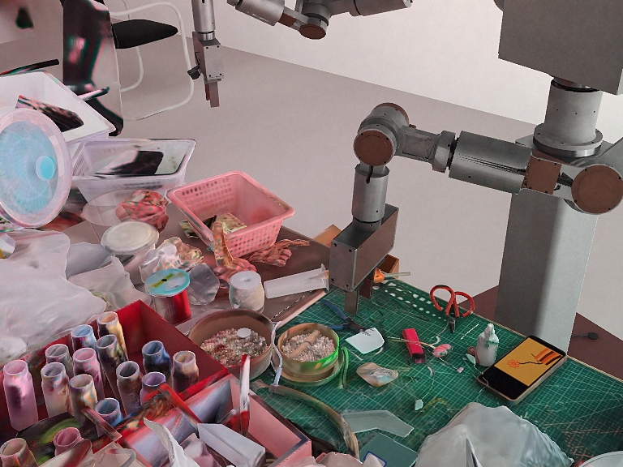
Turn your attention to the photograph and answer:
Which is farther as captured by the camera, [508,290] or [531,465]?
[508,290]

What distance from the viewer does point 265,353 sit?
1087mm

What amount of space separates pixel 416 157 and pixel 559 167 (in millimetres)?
205

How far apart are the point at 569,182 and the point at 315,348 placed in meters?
0.49

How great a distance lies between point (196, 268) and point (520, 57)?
30.08 inches

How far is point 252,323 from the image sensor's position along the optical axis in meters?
1.19

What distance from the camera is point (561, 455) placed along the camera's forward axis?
0.93m

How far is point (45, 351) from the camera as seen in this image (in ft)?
3.37

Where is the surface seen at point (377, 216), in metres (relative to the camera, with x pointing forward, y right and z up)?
(1.036, 0.103, 0.026)

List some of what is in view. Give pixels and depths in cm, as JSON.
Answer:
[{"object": "phone", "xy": [513, 382], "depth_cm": 106.0}, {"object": "blue handled pliers", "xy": [359, 327], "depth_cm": 119.2}, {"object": "pink cylinder", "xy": [22, 382], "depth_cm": 96.5}]

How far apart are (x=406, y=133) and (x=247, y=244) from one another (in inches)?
19.60

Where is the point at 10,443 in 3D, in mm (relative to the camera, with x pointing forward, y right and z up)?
(850, -385, -270)

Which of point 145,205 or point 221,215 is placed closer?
point 145,205

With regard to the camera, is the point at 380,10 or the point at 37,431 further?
the point at 380,10

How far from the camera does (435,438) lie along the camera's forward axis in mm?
971

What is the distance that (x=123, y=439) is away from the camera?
88.0 cm

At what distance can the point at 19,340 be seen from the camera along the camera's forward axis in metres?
1.01

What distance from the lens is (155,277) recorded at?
1178 mm
